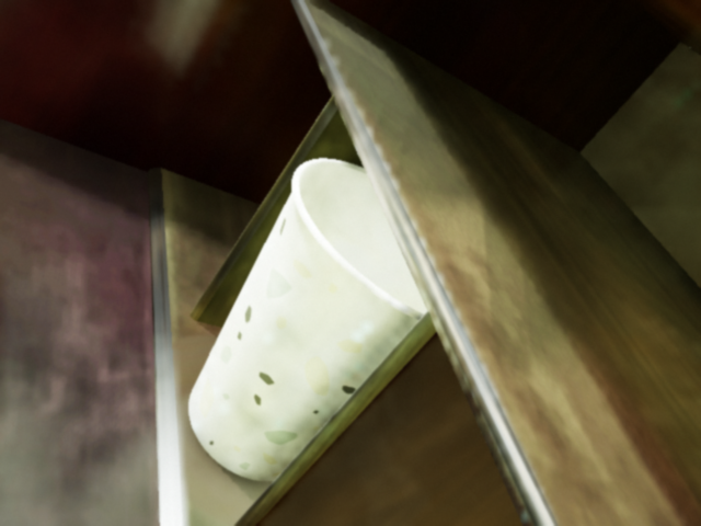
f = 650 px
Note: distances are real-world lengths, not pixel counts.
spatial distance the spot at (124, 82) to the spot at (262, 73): 7.6 cm
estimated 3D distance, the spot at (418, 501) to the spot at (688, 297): 19.3 cm
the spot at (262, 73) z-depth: 37.2 cm
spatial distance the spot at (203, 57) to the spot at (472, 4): 15.7 cm
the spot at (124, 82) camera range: 35.6 cm
